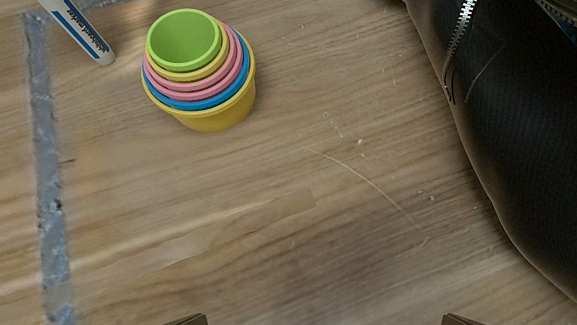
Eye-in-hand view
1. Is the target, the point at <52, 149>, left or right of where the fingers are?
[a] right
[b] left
[b]
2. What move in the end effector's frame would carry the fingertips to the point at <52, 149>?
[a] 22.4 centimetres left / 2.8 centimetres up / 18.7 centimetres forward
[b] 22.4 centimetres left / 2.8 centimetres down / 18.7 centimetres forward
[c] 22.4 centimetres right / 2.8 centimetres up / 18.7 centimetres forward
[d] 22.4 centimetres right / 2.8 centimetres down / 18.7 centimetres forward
[b]
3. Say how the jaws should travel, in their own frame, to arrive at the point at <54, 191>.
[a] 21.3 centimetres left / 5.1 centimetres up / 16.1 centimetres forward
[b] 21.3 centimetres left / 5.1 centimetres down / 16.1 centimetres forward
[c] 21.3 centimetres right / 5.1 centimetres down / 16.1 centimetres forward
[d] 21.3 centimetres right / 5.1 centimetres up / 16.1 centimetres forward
[b]
